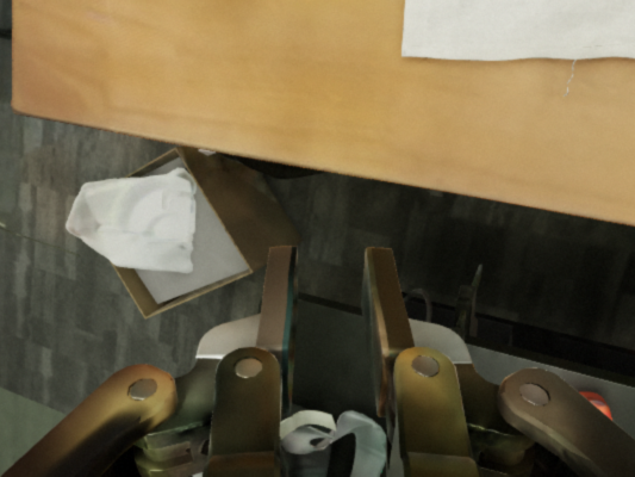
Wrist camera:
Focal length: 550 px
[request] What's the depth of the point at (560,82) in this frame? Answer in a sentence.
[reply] In this image, the depth of the point at (560,82) is roughly 34.5 cm.
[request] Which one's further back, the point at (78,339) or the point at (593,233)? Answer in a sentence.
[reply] Seen from the camera, of the point at (78,339) and the point at (593,233) the further one is the point at (78,339).
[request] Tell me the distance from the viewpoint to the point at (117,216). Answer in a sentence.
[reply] The point at (117,216) lies at roughly 111.0 cm from the camera.
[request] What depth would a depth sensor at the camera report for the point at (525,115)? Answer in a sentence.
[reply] In camera coordinates, the point at (525,115) has a depth of 35.5 cm.
